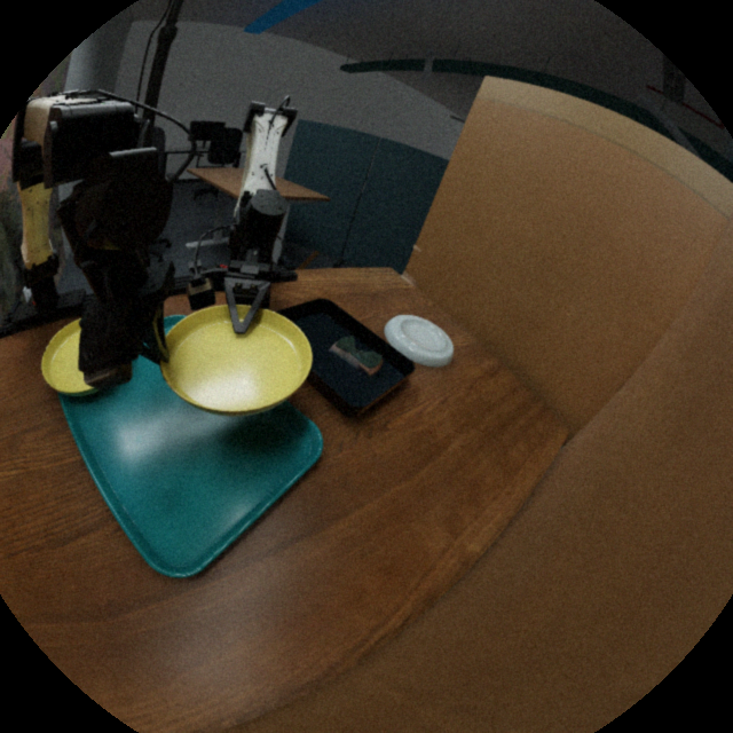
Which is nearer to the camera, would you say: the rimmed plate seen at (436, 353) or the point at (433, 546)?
The point at (433, 546).

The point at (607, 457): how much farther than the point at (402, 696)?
15.3 cm.

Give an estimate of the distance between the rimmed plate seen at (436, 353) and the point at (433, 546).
42.4 cm.

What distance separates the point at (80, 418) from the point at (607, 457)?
71.9 cm.

